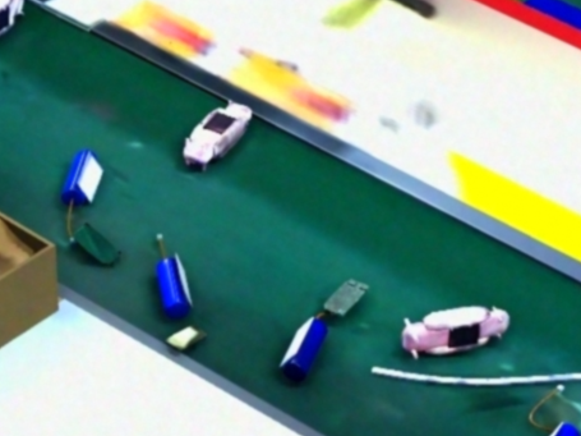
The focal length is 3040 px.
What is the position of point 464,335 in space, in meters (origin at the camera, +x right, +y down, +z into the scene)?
(0.149, 0.100, 2.596)

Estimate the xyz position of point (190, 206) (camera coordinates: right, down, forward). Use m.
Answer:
(-0.091, -0.010, 2.767)

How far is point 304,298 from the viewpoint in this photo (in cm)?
266.3

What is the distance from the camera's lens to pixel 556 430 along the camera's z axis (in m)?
2.495

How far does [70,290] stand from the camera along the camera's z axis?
2661mm

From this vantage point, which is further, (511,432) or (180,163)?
(180,163)

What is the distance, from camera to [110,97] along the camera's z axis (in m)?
2.903

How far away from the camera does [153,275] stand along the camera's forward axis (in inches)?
105.79

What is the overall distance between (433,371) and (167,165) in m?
0.375

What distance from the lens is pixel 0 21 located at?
2.974 metres

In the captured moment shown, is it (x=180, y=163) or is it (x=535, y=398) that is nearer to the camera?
(x=535, y=398)

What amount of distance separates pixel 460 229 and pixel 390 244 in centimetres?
6.8

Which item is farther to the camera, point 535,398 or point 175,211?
point 175,211

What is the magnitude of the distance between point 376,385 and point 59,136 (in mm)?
459

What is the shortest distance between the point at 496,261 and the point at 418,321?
0.112 metres

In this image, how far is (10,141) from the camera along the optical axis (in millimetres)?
2845

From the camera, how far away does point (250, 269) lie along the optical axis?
269.5 centimetres
